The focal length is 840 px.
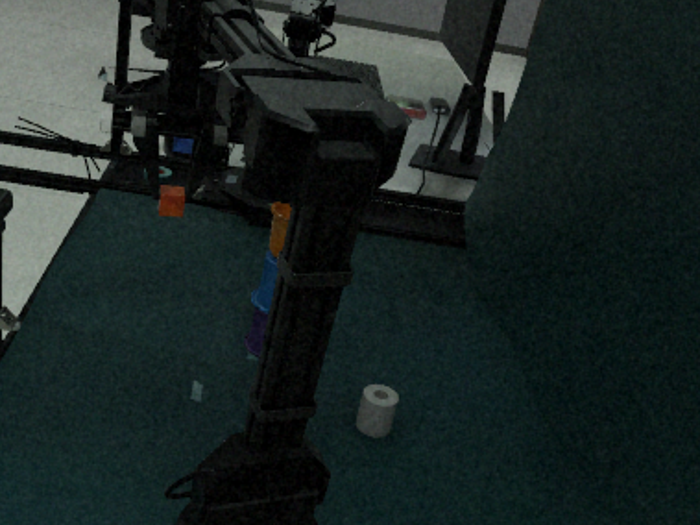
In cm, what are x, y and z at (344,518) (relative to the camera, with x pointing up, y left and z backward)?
(-27.0, 0.6, -87.8)

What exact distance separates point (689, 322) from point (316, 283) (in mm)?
502

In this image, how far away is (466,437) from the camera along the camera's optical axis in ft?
3.44

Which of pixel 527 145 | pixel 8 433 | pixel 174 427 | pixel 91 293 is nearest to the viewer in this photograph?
pixel 8 433

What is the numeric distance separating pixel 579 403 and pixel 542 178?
43.7 cm

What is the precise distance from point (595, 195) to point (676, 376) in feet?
1.17

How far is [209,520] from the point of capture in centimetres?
61.8

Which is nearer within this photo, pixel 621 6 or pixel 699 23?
pixel 699 23

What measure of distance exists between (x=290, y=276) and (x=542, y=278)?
2.665 feet

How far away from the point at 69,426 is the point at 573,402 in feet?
2.01

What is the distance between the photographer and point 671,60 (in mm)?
1007

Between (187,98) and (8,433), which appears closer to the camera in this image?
(187,98)

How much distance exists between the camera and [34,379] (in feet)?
3.21

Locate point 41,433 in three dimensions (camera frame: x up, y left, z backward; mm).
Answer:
(-187, 337, -899)

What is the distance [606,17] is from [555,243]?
33.0 cm

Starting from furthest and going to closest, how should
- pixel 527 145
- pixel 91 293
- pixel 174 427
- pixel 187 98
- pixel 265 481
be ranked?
pixel 527 145 → pixel 91 293 → pixel 174 427 → pixel 187 98 → pixel 265 481

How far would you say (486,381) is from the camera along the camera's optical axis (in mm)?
1170

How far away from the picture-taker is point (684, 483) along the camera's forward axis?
2.658 feet

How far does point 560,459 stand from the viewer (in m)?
1.04

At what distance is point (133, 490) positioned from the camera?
2.793 feet

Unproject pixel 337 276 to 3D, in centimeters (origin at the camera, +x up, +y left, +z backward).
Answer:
(-0.9, 0.8, -52.9)

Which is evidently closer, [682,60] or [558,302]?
[682,60]

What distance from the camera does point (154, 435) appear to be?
0.93 metres
